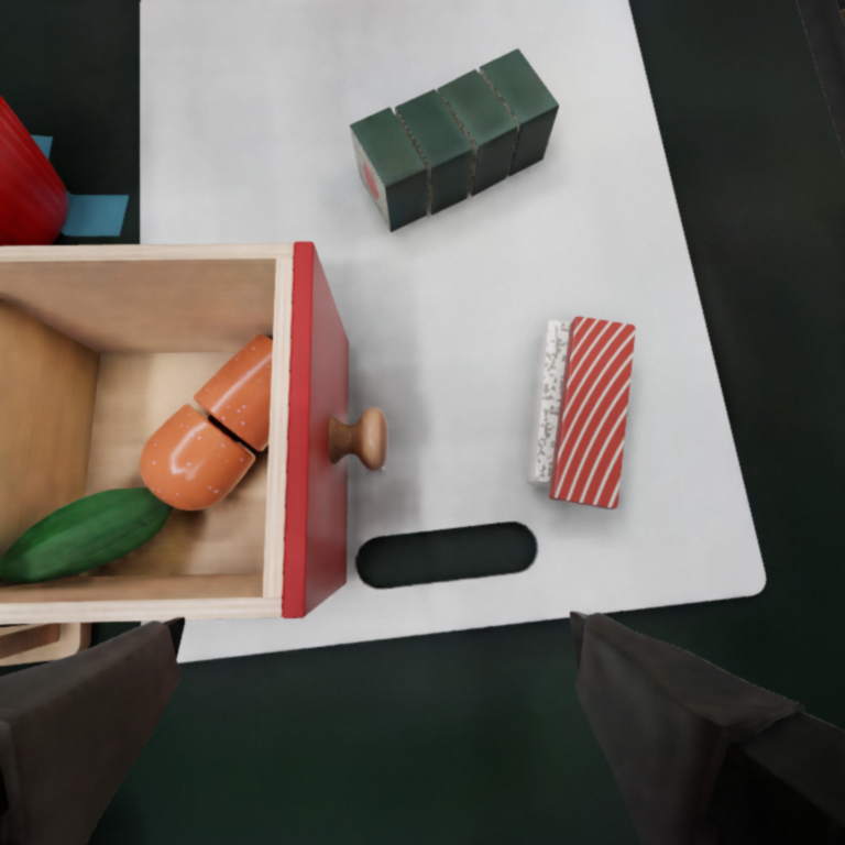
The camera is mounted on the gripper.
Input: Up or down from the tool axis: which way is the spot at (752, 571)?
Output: down
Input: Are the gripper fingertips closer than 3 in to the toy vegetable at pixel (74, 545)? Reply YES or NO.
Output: NO
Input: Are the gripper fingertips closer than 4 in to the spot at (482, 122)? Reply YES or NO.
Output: NO
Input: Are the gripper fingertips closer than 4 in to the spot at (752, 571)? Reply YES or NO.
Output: NO
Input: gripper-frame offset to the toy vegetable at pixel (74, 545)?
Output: left by 4.6 in, down by 1.7 in and forward by 3.7 in
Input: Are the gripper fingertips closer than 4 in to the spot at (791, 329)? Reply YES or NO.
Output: NO
